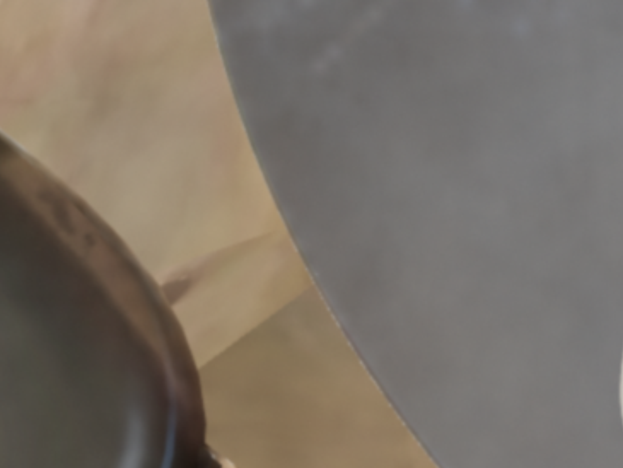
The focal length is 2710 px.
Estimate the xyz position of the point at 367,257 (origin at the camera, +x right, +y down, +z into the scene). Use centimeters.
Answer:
(1.8, 0.8, 88.8)

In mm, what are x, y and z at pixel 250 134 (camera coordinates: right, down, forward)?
(-21, -34, 925)

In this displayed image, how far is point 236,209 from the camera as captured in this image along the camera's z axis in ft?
5.981

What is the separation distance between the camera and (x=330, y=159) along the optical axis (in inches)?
35.78

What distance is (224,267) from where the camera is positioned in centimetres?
180.7

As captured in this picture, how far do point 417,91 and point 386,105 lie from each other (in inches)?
0.45

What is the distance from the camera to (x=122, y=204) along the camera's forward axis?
1.861m

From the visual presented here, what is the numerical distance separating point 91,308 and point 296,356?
50.3 cm

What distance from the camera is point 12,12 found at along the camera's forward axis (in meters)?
1.968

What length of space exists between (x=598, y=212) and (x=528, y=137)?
0.039 m

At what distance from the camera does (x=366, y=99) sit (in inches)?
35.95

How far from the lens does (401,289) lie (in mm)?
878

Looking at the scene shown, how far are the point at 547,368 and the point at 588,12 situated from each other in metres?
0.126

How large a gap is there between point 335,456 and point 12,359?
0.482 metres

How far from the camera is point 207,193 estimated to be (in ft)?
6.027

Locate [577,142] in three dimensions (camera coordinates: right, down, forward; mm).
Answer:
(86, -30, 875)

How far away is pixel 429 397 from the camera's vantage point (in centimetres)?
85.8
